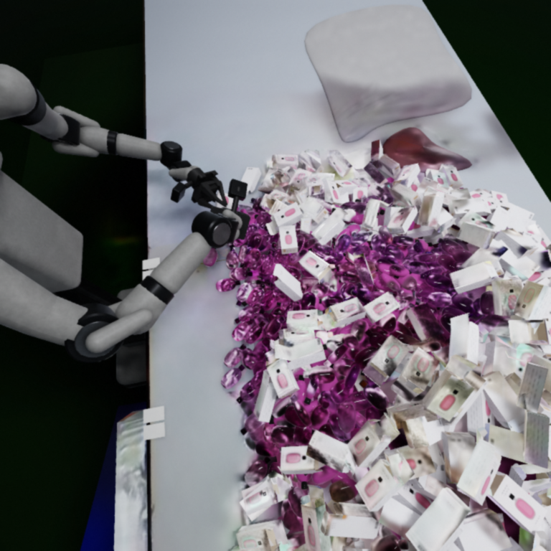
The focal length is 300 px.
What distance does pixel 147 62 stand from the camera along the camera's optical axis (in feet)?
4.463

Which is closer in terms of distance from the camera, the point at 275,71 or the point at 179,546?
the point at 179,546

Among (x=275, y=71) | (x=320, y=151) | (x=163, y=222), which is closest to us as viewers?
(x=163, y=222)

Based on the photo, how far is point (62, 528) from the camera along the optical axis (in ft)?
4.372

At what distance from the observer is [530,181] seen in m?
1.022

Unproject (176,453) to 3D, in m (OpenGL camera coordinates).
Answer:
(-0.253, -0.454, -0.767)

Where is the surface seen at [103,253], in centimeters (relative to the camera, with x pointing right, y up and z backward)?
(-105.6, 13.4, -184.9)

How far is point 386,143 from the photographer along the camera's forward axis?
1.102 metres

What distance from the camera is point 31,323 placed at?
436 mm

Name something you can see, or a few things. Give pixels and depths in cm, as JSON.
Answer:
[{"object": "white box", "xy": [291, 338], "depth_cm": 74.1}]

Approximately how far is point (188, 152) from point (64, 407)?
1403 millimetres

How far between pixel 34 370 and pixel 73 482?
1.992ft

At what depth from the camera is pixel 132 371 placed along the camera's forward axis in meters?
1.384

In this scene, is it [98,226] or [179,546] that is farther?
[98,226]

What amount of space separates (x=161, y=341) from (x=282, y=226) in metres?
0.489

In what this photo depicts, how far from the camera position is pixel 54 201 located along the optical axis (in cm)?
201.8

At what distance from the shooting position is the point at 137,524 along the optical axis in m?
0.782

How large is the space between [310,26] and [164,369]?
1597mm
